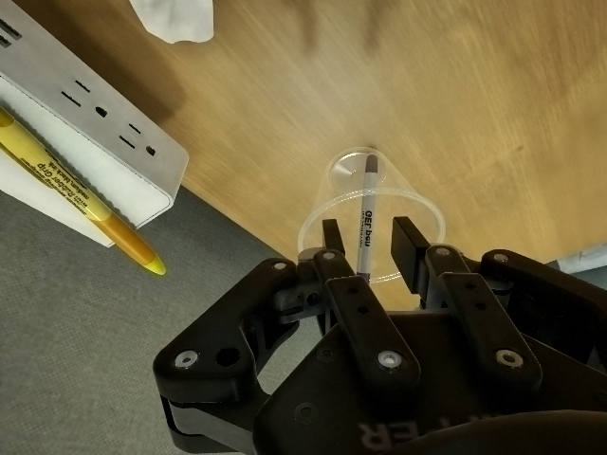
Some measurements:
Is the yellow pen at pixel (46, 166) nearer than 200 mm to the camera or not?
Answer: yes
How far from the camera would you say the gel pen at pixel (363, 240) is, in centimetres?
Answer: 25.5 cm
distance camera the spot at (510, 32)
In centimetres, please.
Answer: 20.3 cm
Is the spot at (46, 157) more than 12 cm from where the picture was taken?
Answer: yes
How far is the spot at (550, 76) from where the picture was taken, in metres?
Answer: 0.222 m
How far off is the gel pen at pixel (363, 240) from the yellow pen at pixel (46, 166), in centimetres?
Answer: 19.5 cm
